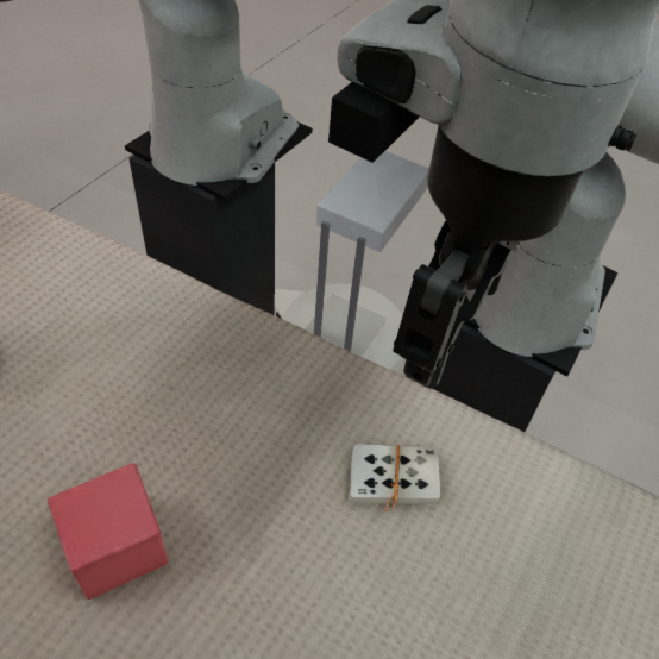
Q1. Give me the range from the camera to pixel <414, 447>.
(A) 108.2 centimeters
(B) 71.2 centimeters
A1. B

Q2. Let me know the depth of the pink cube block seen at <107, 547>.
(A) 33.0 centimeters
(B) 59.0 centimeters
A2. B

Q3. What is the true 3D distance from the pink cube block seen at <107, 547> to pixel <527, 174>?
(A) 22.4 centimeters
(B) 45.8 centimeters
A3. B

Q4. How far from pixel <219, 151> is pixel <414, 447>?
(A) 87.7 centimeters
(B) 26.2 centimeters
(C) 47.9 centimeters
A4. C

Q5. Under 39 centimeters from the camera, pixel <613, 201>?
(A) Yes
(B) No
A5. B

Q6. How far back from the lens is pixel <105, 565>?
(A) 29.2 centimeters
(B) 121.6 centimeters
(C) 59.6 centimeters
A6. C

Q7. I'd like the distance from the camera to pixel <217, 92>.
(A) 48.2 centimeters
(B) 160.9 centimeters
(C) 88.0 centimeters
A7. C

